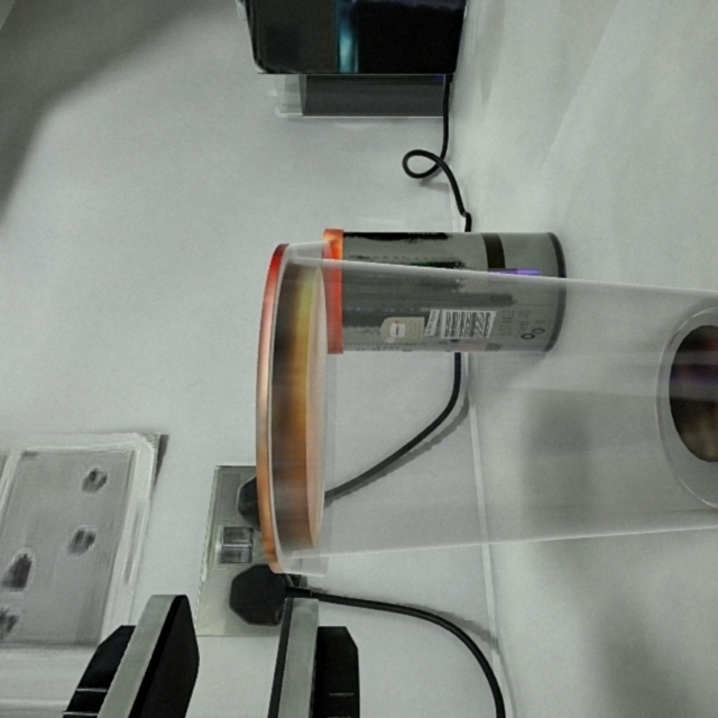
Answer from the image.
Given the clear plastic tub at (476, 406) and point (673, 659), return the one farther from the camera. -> point (673, 659)
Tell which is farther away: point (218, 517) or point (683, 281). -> point (218, 517)
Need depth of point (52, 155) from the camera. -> 74.1 centimeters
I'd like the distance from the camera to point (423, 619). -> 45.8 centimeters
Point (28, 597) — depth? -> 48.7 centimeters
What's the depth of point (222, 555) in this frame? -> 49.9 centimeters
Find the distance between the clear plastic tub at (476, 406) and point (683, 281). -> 11.1 centimeters
